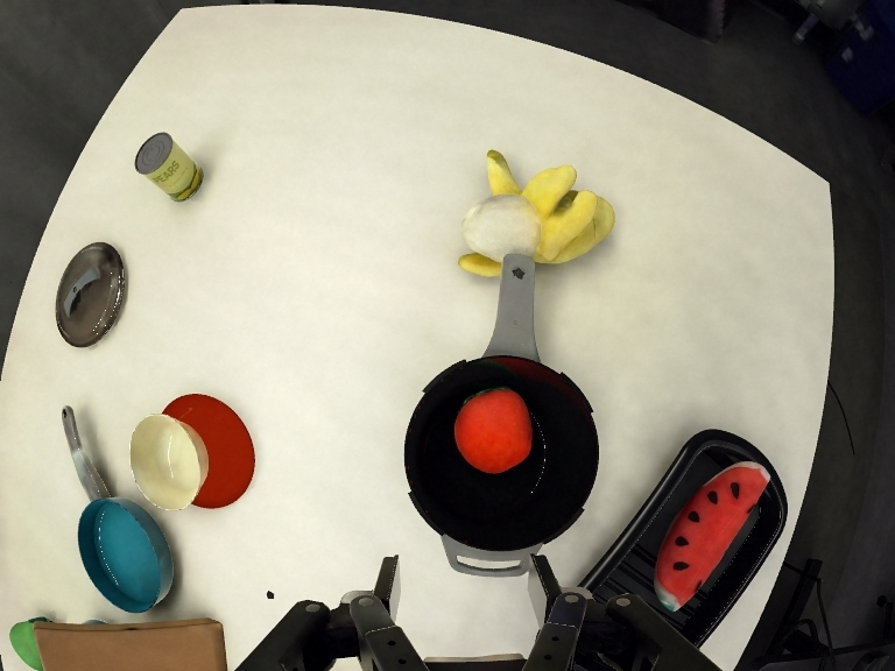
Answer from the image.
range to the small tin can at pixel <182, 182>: 12.7 in
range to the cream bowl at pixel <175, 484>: 11.7 in
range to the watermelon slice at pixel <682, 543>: 10.4 in
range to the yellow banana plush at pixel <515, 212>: 10.8 in
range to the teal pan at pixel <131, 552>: 11.5 in
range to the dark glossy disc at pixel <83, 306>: 12.4 in
